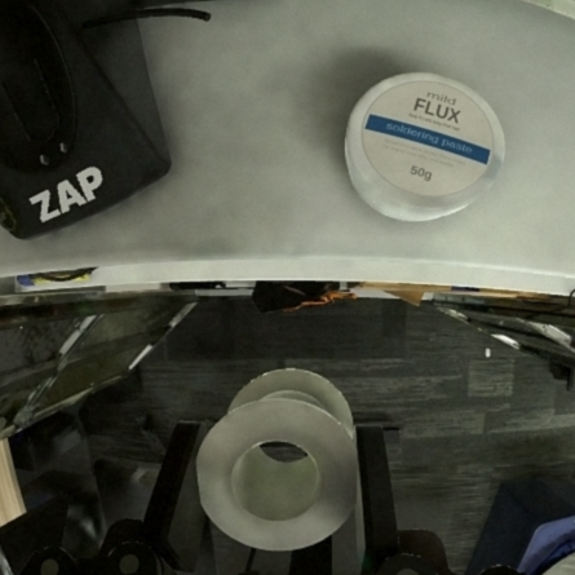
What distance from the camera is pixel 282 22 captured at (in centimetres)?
16.1

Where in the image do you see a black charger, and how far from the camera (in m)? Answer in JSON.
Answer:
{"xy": [16, 124], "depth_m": 0.135}

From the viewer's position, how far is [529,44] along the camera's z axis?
0.150 metres

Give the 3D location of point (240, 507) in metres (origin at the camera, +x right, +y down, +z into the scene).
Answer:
(-0.013, 0.056, 0.088)

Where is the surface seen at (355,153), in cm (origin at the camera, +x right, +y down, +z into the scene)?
(2.2, -4.7, 12.7)

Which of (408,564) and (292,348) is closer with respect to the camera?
(408,564)

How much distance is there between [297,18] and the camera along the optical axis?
0.527 ft

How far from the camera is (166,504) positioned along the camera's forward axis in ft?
0.242

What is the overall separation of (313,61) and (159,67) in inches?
2.90

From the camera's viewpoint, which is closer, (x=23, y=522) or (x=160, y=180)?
(x=160, y=180)

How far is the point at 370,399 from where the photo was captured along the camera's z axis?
1500mm

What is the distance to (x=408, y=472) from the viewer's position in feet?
4.850

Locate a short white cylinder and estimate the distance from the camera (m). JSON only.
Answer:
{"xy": [458, 147], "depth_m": 0.124}

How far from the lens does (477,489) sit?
1445mm

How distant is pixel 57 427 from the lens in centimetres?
135.4

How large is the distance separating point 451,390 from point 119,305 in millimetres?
1300

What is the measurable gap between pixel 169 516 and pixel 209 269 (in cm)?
42.9

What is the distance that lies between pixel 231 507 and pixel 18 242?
0.175 m

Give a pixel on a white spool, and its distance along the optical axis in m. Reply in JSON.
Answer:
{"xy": [271, 499], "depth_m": 0.096}

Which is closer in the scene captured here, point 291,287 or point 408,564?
point 408,564
